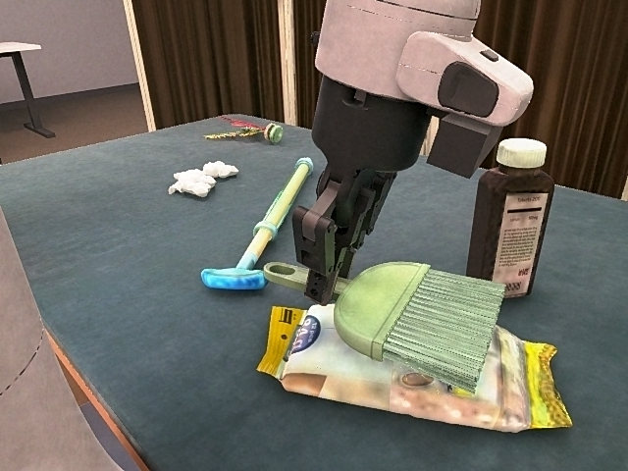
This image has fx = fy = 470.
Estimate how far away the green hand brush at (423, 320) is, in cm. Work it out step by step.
Actual span ≈ 12.0 cm
Edge pixels: (332, 296), (491, 339)
Span in pixels = √((491 − 332)² + (339 − 296)²) = 165 px
Distance = focal length × actual span ÷ span in pixels = 470 × 12.0 ÷ 165 = 34.2 cm
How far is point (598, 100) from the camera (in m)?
1.121
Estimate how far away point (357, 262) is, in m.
0.564
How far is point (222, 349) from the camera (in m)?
0.432
